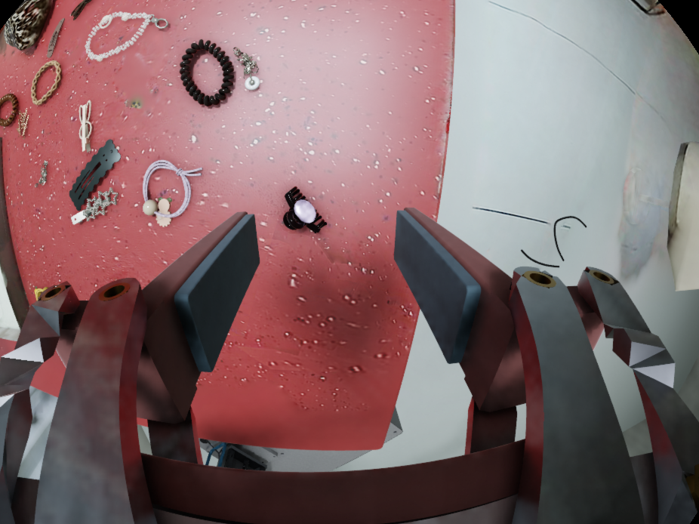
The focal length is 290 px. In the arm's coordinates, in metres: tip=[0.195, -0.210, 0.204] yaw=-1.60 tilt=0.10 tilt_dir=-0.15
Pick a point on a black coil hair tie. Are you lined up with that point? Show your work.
Black coil hair tie: pixel (195, 94)
Where the gripper would land: (323, 198)
Offset right in the image ≈ -0.106 m
Offset up in the image ≈ 0.100 m
Image right, in the arm's axes = (cos(yaw), sin(yaw)) = (cos(-1.60), sin(-1.60)) = (-0.029, -1.000)
Image up, in the arm's axes = (-sin(yaw), cos(yaw)) = (1.000, -0.029)
Move = offset right × image right + offset up × image up = -0.106 × (-0.029, -1.000) + 0.100 × (1.000, -0.029) = (0.103, 0.103) m
Target = tip + move = (0.195, -0.210) + (0.103, 0.103) = (0.298, -0.107) m
Distance to move = √(0.103² + 0.103²) = 0.146 m
Lined up (within 0.02 m)? 0.146 ≥ 0.02, so no
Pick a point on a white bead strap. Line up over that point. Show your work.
White bead strap: pixel (146, 17)
Where the gripper would land: (323, 198)
Offset right in the image ≈ -0.168 m
Offset up in the image ≈ 0.201 m
Image right, in the arm's axes = (cos(yaw), sin(yaw)) = (cos(-1.60), sin(-1.60)) = (-0.029, -1.000)
Image up, in the arm's axes = (-sin(yaw), cos(yaw)) = (1.000, -0.029)
Move = offset right × image right + offset up × image up = -0.168 × (-0.029, -1.000) + 0.201 × (1.000, -0.029) = (0.206, 0.162) m
Target = tip + move = (0.195, -0.210) + (0.206, 0.162) = (0.401, -0.048) m
Distance to move = √(0.206² + 0.162²) = 0.262 m
Lined up already (within 0.02 m)? 0.262 ≥ 0.02, so no
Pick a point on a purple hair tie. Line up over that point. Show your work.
Purple hair tie: pixel (164, 213)
Where the gripper would land: (323, 198)
Offset right in the image ≈ -0.147 m
Offset up in the image ≈ -0.001 m
Image right, in the arm's axes = (cos(yaw), sin(yaw)) = (cos(-1.60), sin(-1.60)) = (-0.029, -1.000)
Image up, in the arm's axes = (-sin(yaw), cos(yaw)) = (1.000, -0.029)
Move = offset right × image right + offset up × image up = -0.147 × (-0.029, -1.000) + (-0.001) × (1.000, -0.029) = (0.003, 0.147) m
Target = tip + move = (0.195, -0.210) + (0.003, 0.147) = (0.198, -0.063) m
Distance to move = √(0.003² + 0.147²) = 0.147 m
Lined up already (within 0.02 m)? 0.147 ≥ 0.02, so no
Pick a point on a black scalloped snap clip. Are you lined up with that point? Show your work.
Black scalloped snap clip: pixel (101, 171)
Where the gripper would land: (323, 198)
Offset right in the image ≈ -0.219 m
Offset up in the image ≈ 0.051 m
Image right, in the arm's axes = (cos(yaw), sin(yaw)) = (cos(-1.60), sin(-1.60)) = (-0.029, -1.000)
Image up, in the arm's axes = (-sin(yaw), cos(yaw)) = (1.000, -0.029)
Move = offset right × image right + offset up × image up = -0.219 × (-0.029, -1.000) + 0.051 × (1.000, -0.029) = (0.057, 0.218) m
Target = tip + move = (0.195, -0.210) + (0.057, 0.218) = (0.252, 0.008) m
Distance to move = √(0.057² + 0.218²) = 0.225 m
Lined up (within 0.02 m)? 0.225 ≥ 0.02, so no
